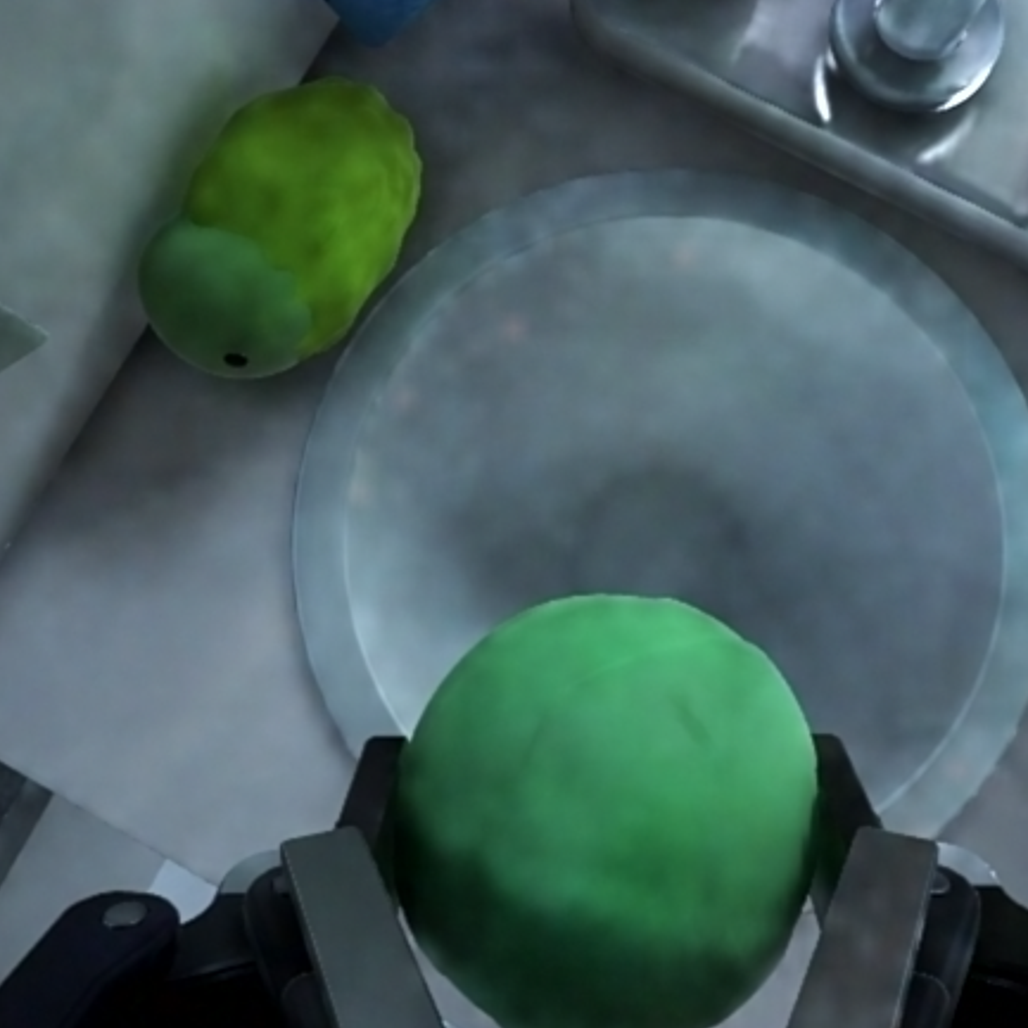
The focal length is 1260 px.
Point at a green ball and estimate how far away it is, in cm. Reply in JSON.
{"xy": [668, 763], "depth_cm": 16.4}
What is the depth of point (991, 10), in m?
0.273
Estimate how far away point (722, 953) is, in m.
0.161
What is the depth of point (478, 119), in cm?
29.4
